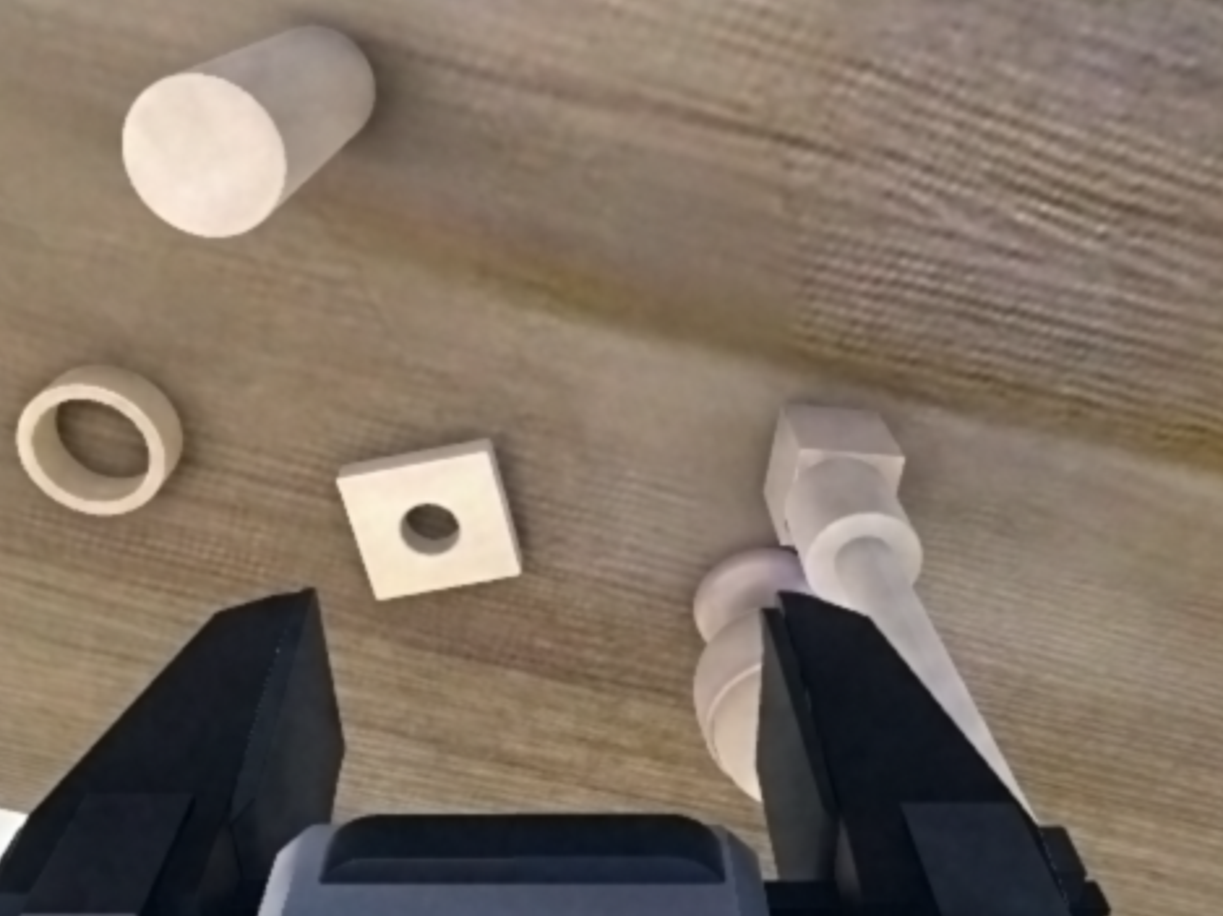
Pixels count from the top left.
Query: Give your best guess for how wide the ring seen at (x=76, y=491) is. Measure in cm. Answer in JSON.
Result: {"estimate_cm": 4.0}
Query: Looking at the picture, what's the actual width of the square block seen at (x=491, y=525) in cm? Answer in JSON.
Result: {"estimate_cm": 4.6}
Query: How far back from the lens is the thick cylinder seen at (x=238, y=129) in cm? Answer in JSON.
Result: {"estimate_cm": 18.8}
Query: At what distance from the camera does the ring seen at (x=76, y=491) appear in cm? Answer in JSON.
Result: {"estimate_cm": 30.7}
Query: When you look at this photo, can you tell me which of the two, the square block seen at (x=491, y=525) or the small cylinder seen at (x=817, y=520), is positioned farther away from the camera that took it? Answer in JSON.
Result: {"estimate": "square block"}
